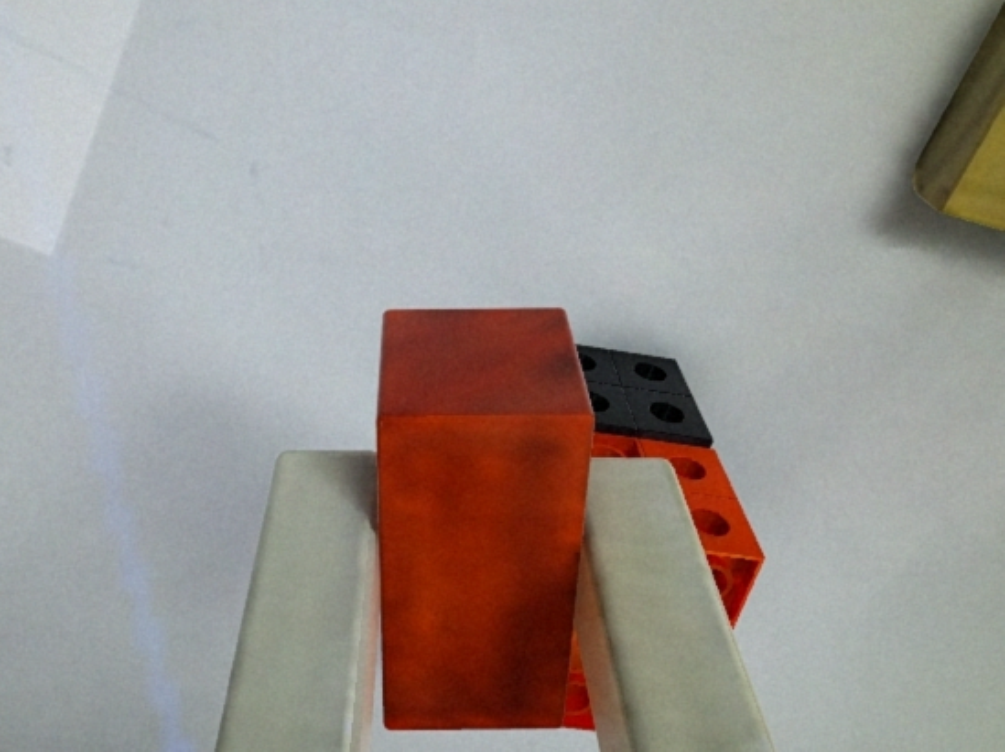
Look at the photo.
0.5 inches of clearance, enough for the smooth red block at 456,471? no
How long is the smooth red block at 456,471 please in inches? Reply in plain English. From one end to the other, the smooth red block at 456,471 is roughly 2.6 inches.
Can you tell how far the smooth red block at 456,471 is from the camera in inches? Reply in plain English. The smooth red block at 456,471 appears at a camera distance of 5.2 inches.
